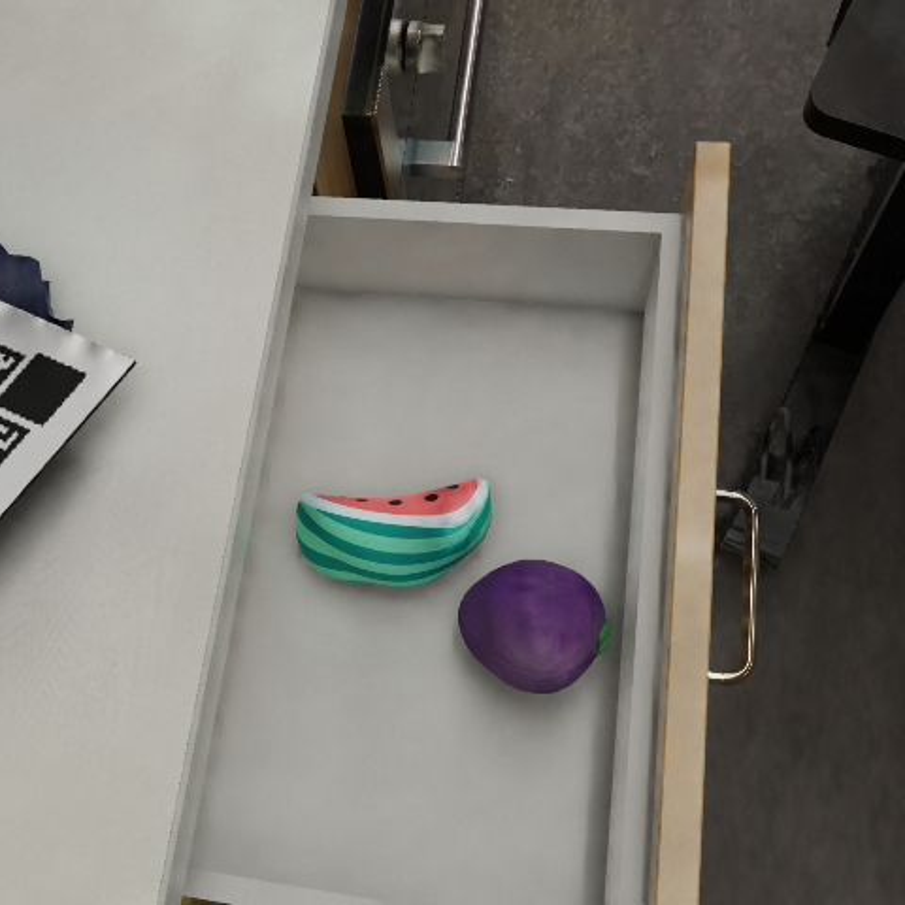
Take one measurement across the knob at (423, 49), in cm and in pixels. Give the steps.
Real size: about 3.8 cm
Endpoints: (423, 22), (423, 73)
Apparent size = 73 - 22 = 51 px
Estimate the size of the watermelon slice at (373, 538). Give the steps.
Real size: about 11.2 cm
Endpoints: (299, 545), (488, 528)
Apparent size = sqrt((488 - 299)^2 + (545 - 528)^2) = 190 px
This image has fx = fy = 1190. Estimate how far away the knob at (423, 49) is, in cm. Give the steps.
Depth = focal length * real size / apparent size = 1190 * 3.8 / 51 = 88.7 cm
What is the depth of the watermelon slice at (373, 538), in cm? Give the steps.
Depth = focal length * real size / apparent size = 1190 * 11.2 / 190 = 70.1 cm
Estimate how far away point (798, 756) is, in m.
1.314
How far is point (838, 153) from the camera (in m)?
1.581
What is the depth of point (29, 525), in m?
0.594
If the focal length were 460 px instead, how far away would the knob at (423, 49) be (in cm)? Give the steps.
Depth = focal length * real size / apparent size = 460 * 3.8 / 51 = 34.3 cm
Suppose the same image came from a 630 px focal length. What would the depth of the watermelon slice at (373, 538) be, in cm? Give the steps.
Depth = focal length * real size / apparent size = 630 * 11.2 / 190 = 37.1 cm
